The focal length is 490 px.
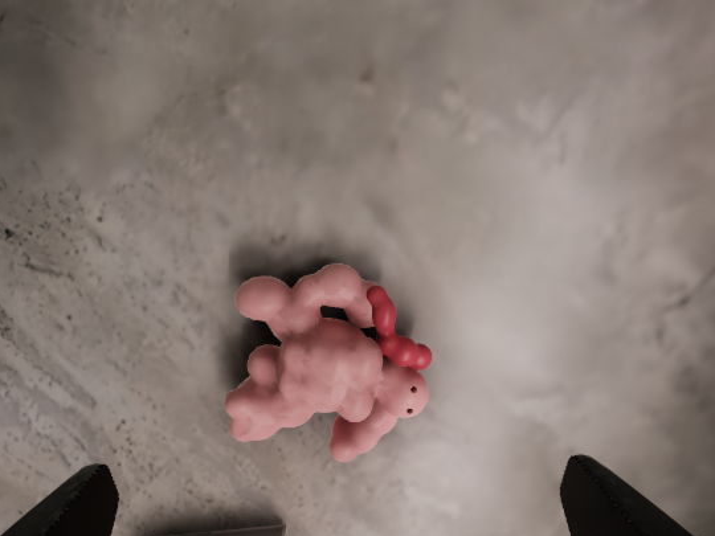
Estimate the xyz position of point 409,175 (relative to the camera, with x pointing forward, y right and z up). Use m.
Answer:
(0.170, 0.018, 0.032)

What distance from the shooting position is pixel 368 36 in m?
0.161

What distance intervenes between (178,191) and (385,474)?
131mm

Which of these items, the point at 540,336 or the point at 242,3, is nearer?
the point at 242,3

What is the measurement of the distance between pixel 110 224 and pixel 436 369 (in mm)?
128

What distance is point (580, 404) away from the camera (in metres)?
0.189

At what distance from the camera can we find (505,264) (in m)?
0.178

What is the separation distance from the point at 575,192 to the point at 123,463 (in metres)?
0.194

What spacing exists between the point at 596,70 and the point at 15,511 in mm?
268

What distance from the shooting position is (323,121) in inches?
6.50

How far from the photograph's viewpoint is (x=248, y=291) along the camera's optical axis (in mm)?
157

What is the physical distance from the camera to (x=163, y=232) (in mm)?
170

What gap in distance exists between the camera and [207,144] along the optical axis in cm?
16.5

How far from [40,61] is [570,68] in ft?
0.573

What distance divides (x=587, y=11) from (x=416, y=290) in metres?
0.107

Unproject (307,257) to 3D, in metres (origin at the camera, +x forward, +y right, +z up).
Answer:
(0.174, -0.018, 0.004)

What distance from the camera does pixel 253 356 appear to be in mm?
166

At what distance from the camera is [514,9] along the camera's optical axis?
161 millimetres

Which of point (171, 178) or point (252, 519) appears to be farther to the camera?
point (252, 519)

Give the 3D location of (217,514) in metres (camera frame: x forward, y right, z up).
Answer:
(0.192, -0.055, -0.097)

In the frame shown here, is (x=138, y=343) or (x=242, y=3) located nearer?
(x=242, y=3)
